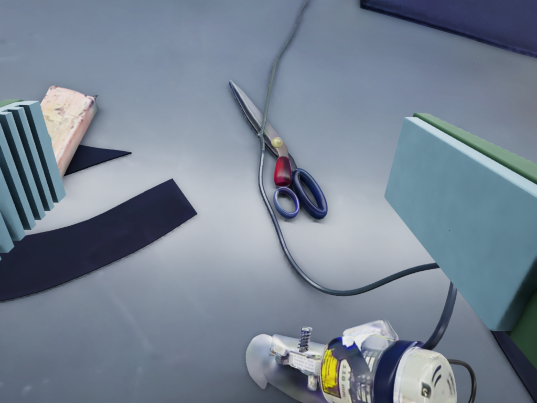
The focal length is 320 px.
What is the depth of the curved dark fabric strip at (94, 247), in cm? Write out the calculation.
Real size ≈ 6.6 cm
Endpoints: (84, 220), (102, 267)
Size in pixels = √((102 − 84)² + (267 − 220)²) = 50 px
Distance = focal length × real size / size in pixels = 320 × 6.6 / 50 = 42.2 cm
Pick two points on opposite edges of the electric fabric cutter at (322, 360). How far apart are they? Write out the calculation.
Real size ≈ 24.5 cm
Endpoints: (246, 360), (462, 360)
Size in pixels = 462 − 246 = 216 px
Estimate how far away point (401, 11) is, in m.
0.77
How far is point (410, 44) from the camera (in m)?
0.75
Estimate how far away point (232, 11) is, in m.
0.64
